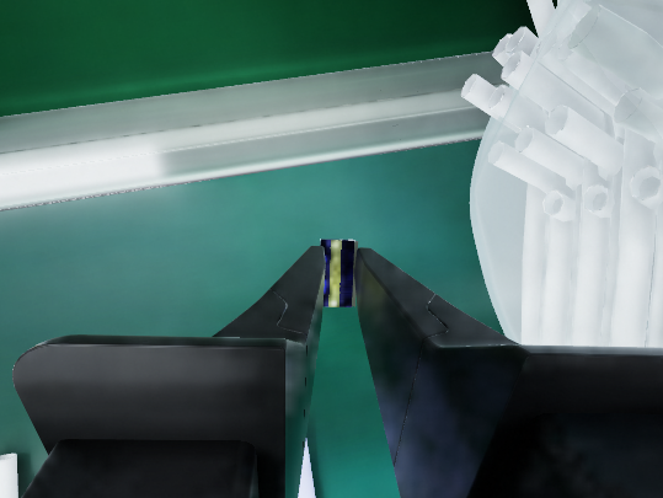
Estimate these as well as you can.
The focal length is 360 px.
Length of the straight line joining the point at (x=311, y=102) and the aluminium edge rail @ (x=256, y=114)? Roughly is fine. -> 3 cm.
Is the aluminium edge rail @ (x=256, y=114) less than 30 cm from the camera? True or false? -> True.
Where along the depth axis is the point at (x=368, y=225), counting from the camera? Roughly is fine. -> 19 cm.
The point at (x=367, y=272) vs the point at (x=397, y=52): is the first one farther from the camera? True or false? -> False.
